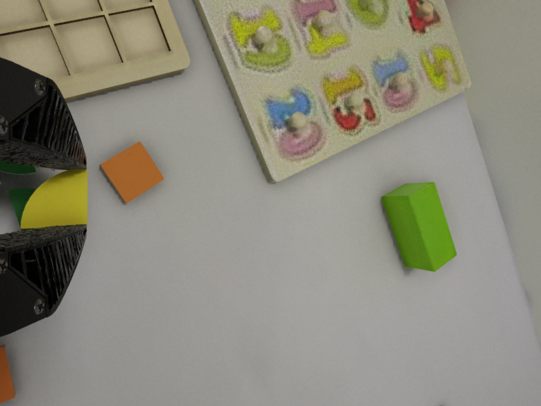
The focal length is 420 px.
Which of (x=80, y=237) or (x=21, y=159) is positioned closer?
(x=21, y=159)

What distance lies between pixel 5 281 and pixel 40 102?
0.06 meters

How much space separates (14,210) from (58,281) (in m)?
0.09

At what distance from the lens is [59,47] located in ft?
0.71

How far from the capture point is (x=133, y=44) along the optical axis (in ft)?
0.79

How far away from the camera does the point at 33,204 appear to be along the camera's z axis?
6.98 inches

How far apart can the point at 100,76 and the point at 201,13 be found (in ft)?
0.26

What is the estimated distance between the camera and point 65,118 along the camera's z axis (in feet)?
0.51

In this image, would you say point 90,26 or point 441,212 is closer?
point 90,26

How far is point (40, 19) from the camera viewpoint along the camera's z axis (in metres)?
0.22

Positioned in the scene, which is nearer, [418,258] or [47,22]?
[47,22]

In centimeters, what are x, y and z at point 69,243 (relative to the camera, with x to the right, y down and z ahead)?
(-7.7, 1.5, 16.0)

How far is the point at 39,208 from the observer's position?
0.18 metres

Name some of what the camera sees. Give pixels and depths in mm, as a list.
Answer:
- green rectangular block (409, 219): 320 mm

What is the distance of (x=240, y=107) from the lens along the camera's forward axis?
0.901 ft

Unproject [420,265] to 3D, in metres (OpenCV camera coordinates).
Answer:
(0.116, 0.048, 0.332)

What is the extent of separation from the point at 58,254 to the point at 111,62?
0.13 metres

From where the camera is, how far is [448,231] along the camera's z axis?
1.083ft
